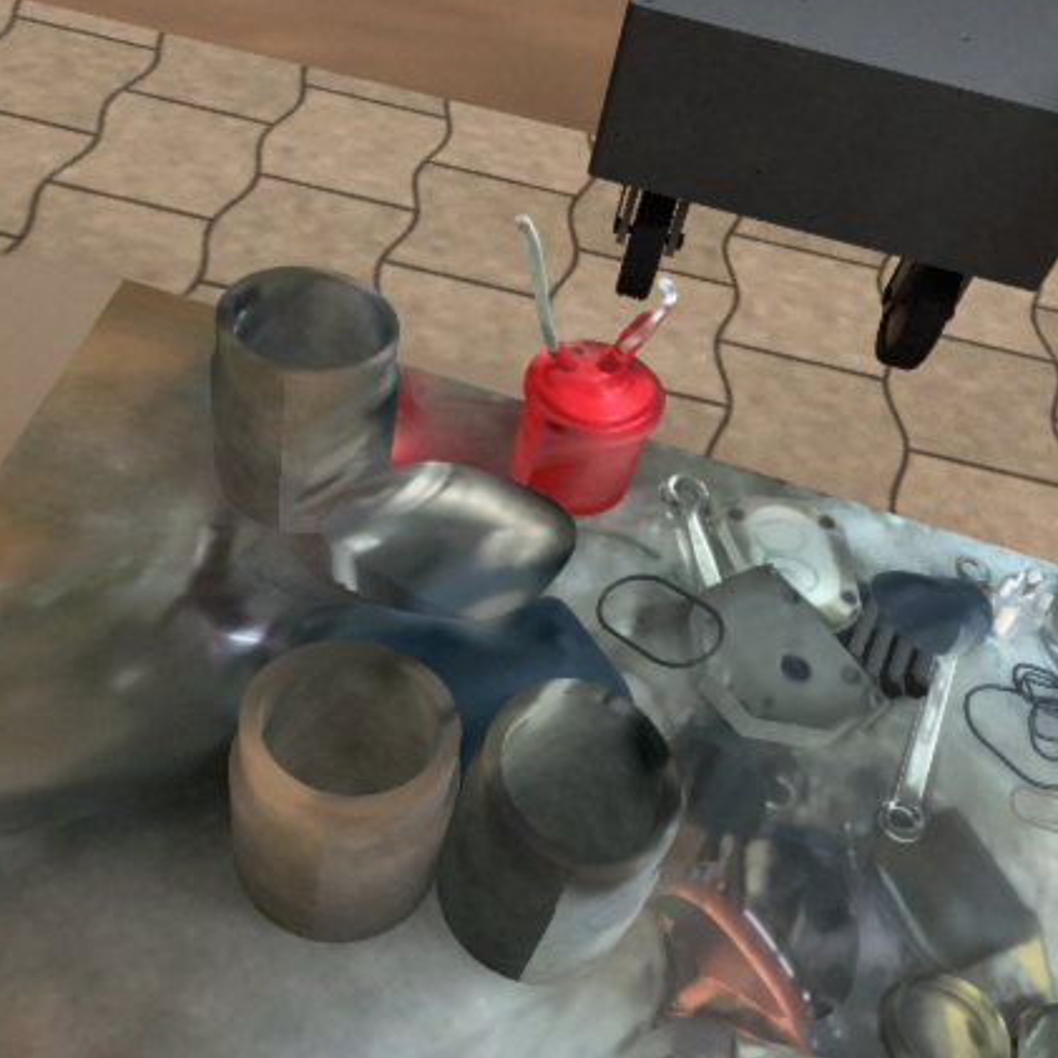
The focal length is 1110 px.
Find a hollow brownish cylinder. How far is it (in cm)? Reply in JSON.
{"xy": [312, 750], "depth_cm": 62.1}
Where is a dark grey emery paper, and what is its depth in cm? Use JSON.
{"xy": [946, 888], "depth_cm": 67.4}
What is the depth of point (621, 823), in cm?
61.0
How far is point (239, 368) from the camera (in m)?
0.681
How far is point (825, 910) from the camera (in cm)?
65.4
